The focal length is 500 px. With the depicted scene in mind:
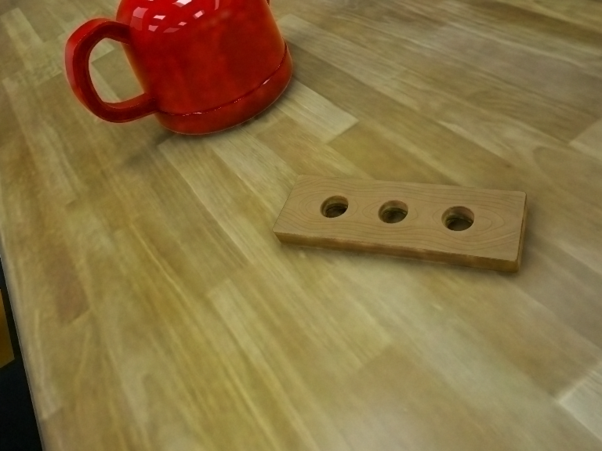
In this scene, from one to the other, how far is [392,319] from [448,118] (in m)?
0.135

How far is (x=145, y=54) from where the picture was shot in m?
0.309

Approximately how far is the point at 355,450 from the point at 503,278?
0.095 m

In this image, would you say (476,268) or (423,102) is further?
(423,102)

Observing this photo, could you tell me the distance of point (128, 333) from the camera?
0.251 m

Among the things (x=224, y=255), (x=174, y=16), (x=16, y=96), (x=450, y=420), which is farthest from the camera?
(x=16, y=96)

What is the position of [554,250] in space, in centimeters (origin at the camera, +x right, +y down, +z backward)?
(10.9, 1.1, -21.7)

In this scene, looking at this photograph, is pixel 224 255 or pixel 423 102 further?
pixel 423 102

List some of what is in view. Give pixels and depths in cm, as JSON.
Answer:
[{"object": "red teapot", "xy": [219, 75], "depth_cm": 31.5}, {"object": "brown flat block", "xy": [296, 225], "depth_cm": 25.2}]

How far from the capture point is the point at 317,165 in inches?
11.60

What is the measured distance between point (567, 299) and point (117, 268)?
226mm

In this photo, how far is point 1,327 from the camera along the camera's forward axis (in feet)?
4.336

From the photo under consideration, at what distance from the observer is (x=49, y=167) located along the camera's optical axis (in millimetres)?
376

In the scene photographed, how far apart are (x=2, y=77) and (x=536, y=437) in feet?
1.856

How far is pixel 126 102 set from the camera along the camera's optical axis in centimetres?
33.5

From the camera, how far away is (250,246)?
26.7 centimetres

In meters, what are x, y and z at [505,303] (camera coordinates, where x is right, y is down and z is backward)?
(0.084, 0.032, -0.207)

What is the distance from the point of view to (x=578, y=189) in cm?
23.4
